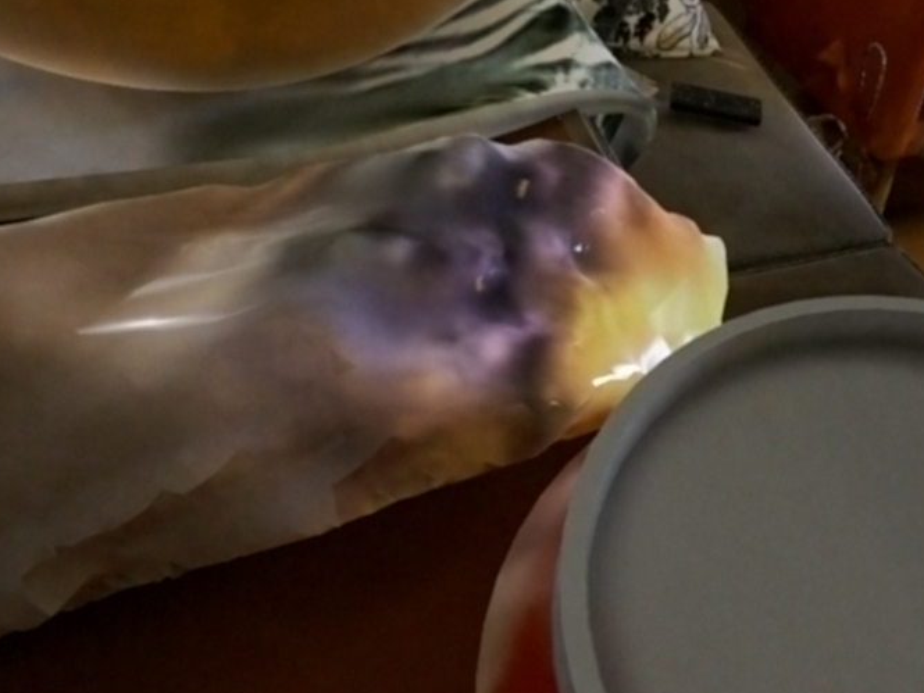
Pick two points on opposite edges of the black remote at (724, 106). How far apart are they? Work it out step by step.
Real size ≈ 16.2 cm
Edge pixels: (670, 95), (762, 114)
Size in pixels = √((762 − 670)² + (114 − 95)²) = 94 px
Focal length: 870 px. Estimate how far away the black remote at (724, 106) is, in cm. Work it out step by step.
Depth = focal length × real size ÷ size in pixels = 870 × 16.2 ÷ 94 = 149.9 cm
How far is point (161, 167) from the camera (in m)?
0.26
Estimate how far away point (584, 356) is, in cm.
15.1
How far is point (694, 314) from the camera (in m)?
0.18
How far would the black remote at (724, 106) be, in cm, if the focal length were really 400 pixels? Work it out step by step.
Depth = focal length × real size ÷ size in pixels = 400 × 16.2 ÷ 94 = 68.9 cm
